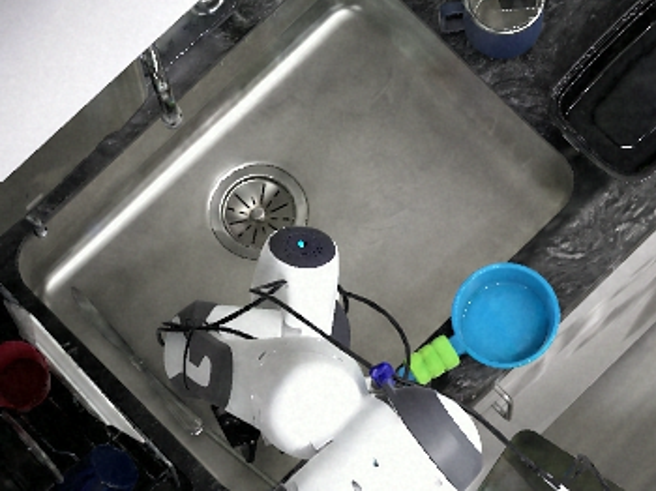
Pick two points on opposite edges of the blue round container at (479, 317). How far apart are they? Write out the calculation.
Real size ≈ 10.4 cm
Edges: (472, 274), (488, 365)
Size in pixels = √((488 − 472)² + (365 − 274)²) = 92 px
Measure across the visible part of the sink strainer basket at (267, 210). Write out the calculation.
Real size ≈ 8.1 cm
Edges: (229, 231), (284, 191)
Size in pixels = √((284 − 229)² + (231 − 191)²) = 68 px
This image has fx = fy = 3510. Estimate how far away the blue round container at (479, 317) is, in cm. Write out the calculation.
Depth = focal length × real size ÷ size in pixels = 3510 × 10.4 ÷ 92 = 396.8 cm
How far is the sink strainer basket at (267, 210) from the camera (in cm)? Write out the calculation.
Depth = focal length × real size ÷ size in pixels = 3510 × 8.1 ÷ 68 = 418.1 cm
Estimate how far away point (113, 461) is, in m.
3.678
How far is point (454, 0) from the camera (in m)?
3.991
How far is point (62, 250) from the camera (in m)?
4.040
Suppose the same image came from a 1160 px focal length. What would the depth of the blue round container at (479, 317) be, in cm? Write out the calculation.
Depth = focal length × real size ÷ size in pixels = 1160 × 10.4 ÷ 92 = 131.1 cm
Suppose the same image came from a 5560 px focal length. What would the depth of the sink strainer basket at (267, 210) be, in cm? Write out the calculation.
Depth = focal length × real size ÷ size in pixels = 5560 × 8.1 ÷ 68 = 662.3 cm
